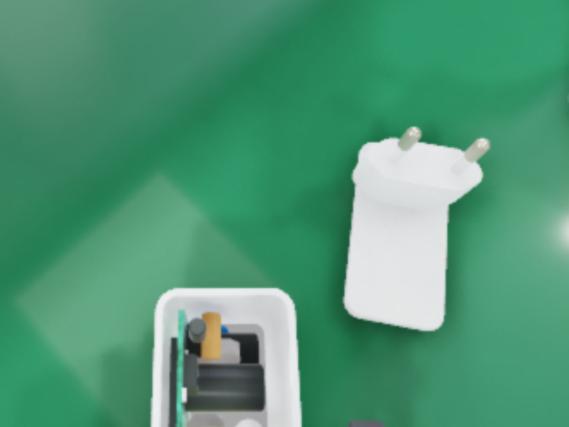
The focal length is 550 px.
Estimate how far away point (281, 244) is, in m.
0.181
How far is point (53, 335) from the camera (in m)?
0.171
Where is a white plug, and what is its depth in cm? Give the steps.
Position in the image: (384, 208)
Edges: (388, 324), (424, 144)
Apparent size = sqrt((424 - 388)**2 + (324 - 144)**2) = 184 px
Real size ~ 5.5 cm
Depth = focal length * real size / apparent size = 550 * 5.5 / 184 = 16.4 cm
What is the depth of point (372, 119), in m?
0.198
